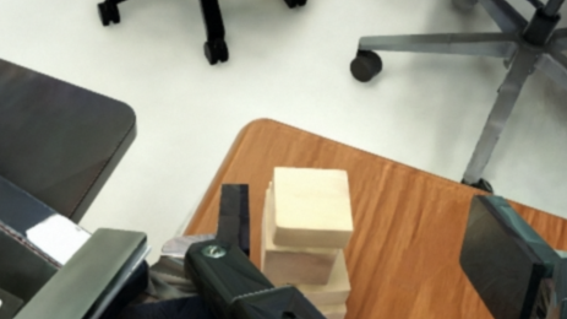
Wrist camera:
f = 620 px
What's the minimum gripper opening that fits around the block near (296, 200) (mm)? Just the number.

31

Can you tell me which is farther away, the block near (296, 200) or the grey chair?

grey chair

